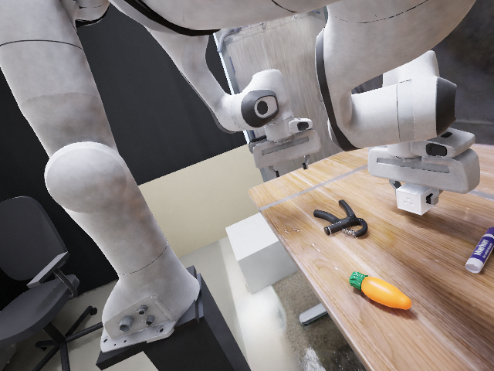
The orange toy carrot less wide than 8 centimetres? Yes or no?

yes

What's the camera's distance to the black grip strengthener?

About 57.2 centimetres from the camera.

